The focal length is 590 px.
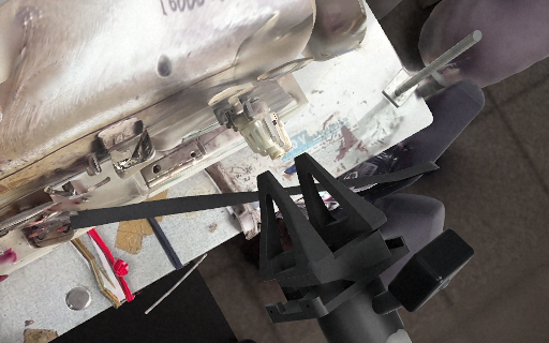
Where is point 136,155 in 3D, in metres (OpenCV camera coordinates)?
(-0.100, -0.011, 0.427)

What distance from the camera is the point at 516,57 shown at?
1.41 metres

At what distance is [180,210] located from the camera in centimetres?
61.9

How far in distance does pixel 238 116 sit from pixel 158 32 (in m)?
0.08

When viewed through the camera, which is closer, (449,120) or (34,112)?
(34,112)

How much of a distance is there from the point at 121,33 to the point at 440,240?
0.25 m

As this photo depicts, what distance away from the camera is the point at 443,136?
1.22m

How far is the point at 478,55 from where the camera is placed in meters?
1.43

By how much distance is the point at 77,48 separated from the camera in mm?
406

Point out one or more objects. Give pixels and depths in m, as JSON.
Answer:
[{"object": "red band", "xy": [118, 265], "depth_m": 0.681}, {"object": "tan strip", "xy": [93, 264], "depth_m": 0.684}, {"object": "navy band", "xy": [174, 258], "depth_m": 0.712}, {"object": "dark grey strip", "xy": [227, 200], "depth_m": 0.642}]

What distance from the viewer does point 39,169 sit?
1.313ft

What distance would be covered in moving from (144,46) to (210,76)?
0.05 metres

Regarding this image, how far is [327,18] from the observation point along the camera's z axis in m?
0.54

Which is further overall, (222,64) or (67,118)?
(222,64)

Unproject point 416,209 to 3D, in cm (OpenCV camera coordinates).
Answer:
(29.4, 7.9, 121.6)

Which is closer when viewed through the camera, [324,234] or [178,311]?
[324,234]

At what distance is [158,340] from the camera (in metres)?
1.40

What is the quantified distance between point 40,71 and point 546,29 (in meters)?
1.30
